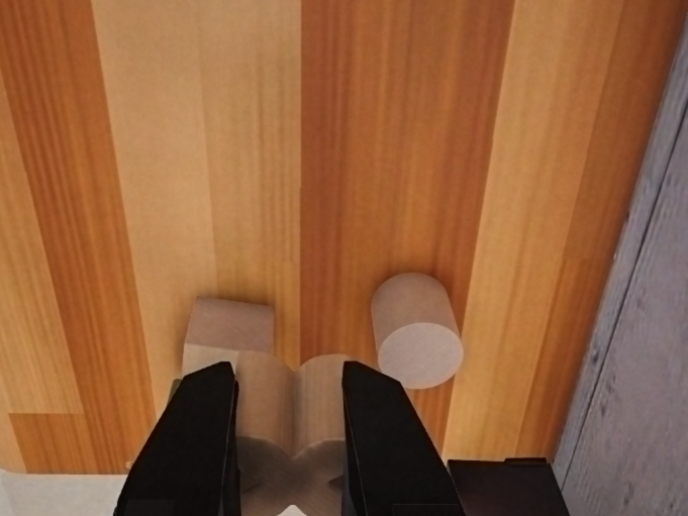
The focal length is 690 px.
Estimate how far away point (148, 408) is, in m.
0.280
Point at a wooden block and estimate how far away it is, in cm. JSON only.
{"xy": [277, 463], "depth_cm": 12.8}
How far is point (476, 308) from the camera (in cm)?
25.1
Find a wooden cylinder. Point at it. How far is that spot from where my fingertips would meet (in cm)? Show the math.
Where the fingertips would meet: pixel (294, 405), depth ≈ 14.5 cm
Wooden cylinder: pixel (423, 311), depth ≈ 22.3 cm
Ahead = object depth − fingertip depth = 22.3 − 14.5 = 7.8 cm
Right of the fingertips ≈ 4.1 cm
Down from the fingertips ≈ -1.8 cm
Straight-line distance = √(ahead² + right² + down²) = √(7.8² + 4.1² + (-1.8)²) = 9.0 cm
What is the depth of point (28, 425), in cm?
28.7
